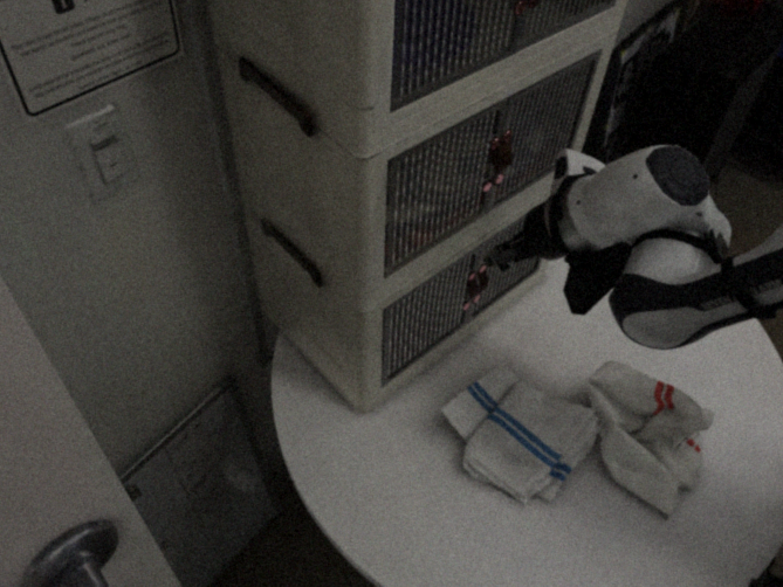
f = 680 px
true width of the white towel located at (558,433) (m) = 0.212
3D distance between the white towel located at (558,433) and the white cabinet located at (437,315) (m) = 0.263
